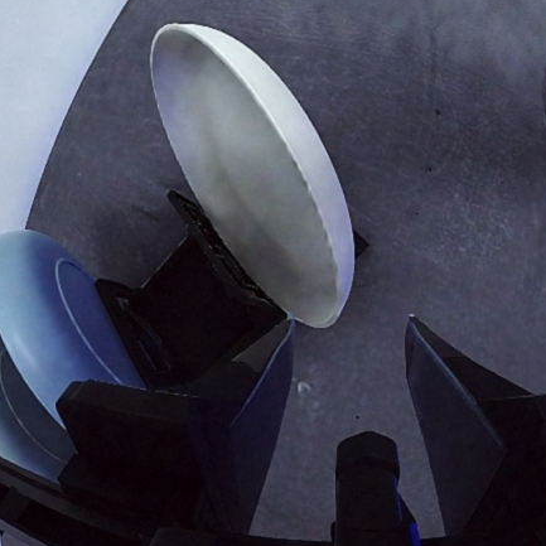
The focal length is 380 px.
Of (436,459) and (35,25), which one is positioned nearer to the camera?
(436,459)

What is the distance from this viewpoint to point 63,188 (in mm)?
451

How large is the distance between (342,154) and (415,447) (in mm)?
233

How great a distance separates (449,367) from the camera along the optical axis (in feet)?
0.282

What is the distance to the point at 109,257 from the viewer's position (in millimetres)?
387

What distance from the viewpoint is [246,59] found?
4.99 inches

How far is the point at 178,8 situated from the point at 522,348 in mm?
558

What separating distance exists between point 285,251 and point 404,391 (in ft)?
0.432

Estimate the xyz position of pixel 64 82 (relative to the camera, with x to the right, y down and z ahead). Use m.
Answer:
(-0.331, -0.276, 0.468)

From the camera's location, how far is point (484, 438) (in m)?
0.062

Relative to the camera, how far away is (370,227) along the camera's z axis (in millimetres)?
273

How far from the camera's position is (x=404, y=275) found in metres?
0.258

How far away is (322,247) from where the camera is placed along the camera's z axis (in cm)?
21.2

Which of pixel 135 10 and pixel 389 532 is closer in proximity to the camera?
pixel 389 532

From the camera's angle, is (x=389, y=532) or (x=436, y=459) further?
(x=436, y=459)

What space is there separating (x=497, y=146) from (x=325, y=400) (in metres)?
0.232

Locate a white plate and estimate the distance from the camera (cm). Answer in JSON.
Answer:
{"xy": [302, 242], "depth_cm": 23.4}

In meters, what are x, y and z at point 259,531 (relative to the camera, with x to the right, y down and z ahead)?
(-0.019, 0.226, 0.278)
